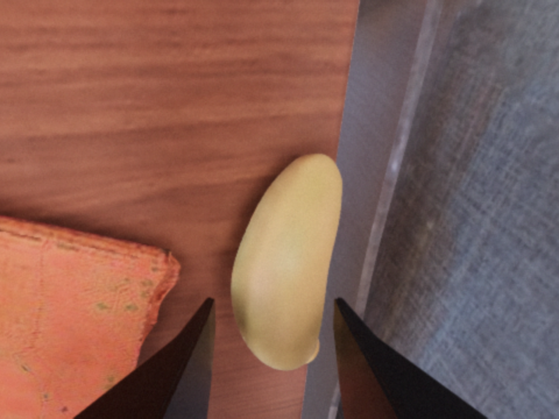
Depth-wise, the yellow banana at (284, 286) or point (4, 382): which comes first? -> yellow banana at (284, 286)
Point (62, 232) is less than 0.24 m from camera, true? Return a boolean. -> true
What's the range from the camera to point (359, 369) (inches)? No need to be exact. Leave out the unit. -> 4
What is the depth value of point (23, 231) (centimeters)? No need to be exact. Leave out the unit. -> 11
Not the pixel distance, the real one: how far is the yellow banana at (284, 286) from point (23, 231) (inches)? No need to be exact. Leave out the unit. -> 3
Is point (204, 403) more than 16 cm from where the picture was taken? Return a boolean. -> false
